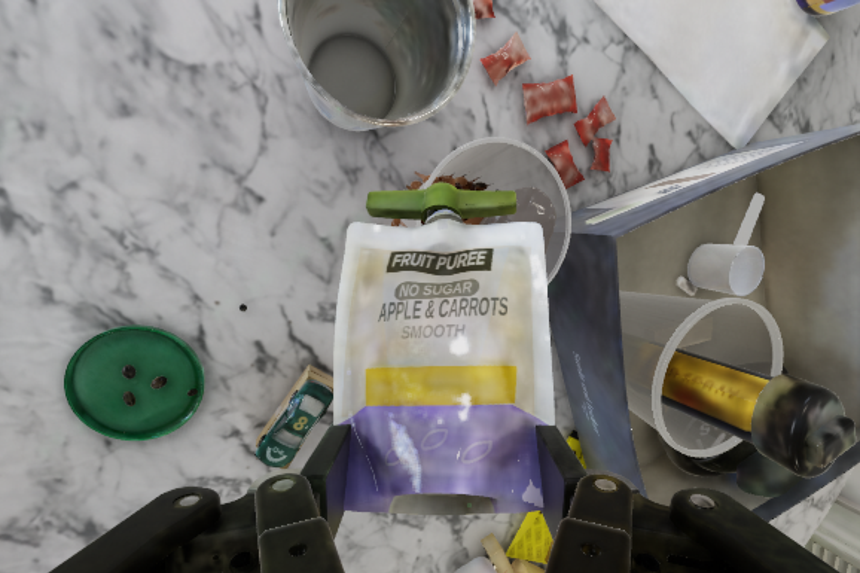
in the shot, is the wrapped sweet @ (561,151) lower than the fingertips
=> no
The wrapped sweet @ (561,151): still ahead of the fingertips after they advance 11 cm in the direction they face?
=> yes
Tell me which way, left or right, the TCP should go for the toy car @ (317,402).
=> left
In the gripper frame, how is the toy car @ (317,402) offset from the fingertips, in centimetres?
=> left 9.1 cm; down 4.8 cm; forward 17.5 cm
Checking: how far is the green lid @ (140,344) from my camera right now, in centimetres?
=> 32.5 cm
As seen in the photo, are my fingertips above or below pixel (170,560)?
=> above
